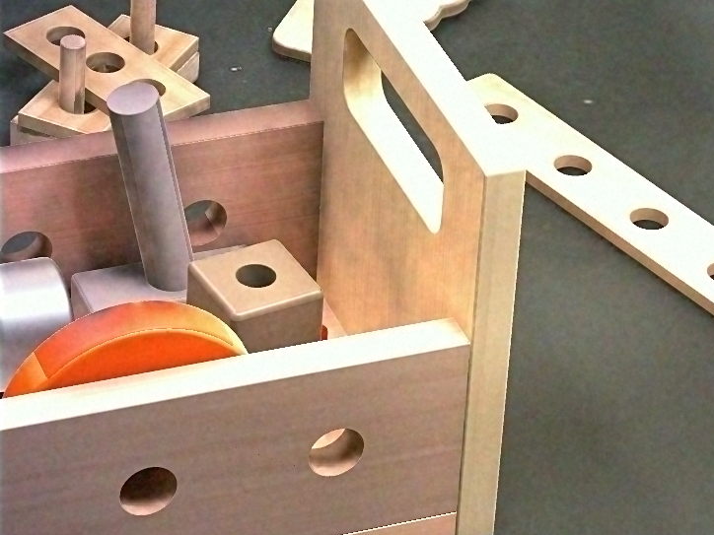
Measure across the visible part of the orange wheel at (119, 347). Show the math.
True size ≈ 1.9 cm
Edges: (112, 305), (125, 376)
Size in the image = sqrt((125 - 112)^2 + (376 - 305)^2) = 72 px
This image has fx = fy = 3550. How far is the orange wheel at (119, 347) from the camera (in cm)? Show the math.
Depth = focal length * true size / size in the image = 3550 * 1.9 / 72 = 93.7 cm
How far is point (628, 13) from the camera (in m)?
1.230
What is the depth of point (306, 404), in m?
0.935
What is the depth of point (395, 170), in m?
0.981
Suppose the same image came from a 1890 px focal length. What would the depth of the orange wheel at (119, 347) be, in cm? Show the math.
Depth = focal length * true size / size in the image = 1890 * 1.9 / 72 = 49.9 cm
